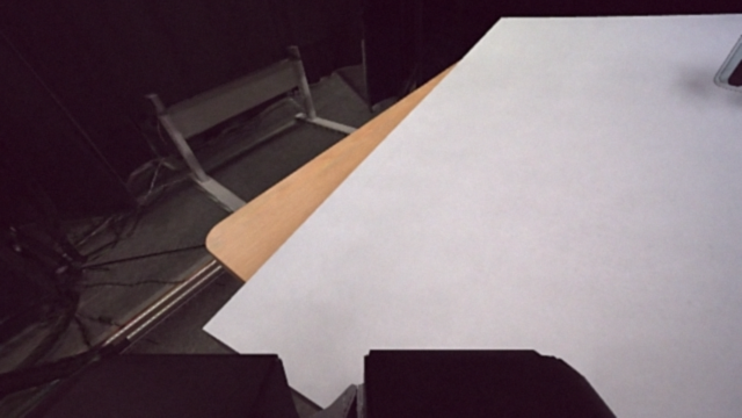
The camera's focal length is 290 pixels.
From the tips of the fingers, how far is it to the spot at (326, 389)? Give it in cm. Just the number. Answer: 2.4
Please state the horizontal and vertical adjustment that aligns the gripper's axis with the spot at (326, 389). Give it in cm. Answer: 1.5 to the left / 1.6 down
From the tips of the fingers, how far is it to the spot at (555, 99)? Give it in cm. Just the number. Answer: 36.2
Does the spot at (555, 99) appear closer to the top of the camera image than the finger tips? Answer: yes
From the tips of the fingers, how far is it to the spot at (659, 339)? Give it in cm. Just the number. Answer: 14.3
